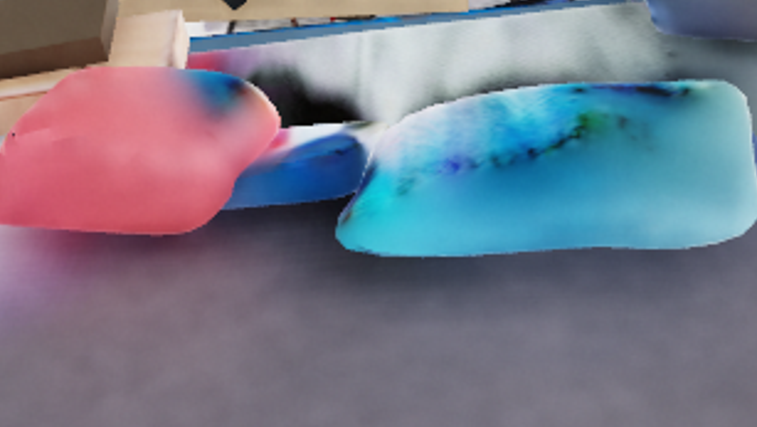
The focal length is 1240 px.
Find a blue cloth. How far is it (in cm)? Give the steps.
Pixel: (662, 191)
Opposite edges: (362, 175), (754, 161)
Apparent size = √((754 − 362)² + (175 − 161)²) = 392 px
Real size ≈ 13.4 cm
Distance = focal length × real size ÷ apparent size = 1240 × 13.4 ÷ 392 = 42.4 cm
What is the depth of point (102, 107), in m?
0.447
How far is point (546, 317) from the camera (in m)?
0.408
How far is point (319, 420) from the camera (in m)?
0.386
